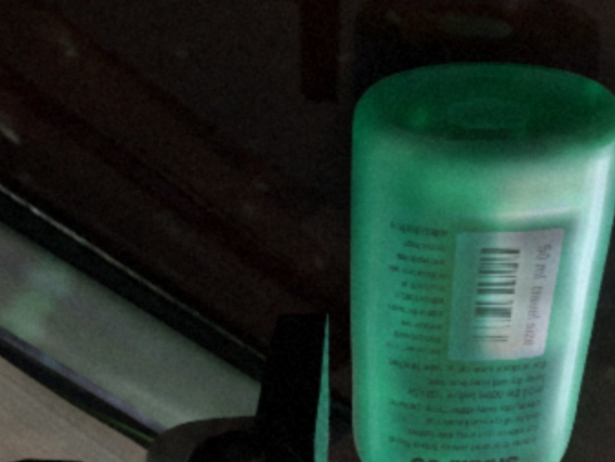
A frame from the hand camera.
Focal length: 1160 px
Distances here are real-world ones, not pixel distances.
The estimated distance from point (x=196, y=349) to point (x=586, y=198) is 81 millimetres.
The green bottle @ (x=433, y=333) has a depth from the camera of 181 millimetres.
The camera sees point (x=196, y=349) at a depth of 212 millimetres.
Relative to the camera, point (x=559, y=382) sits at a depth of 191 millimetres.
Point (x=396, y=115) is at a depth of 166 millimetres.
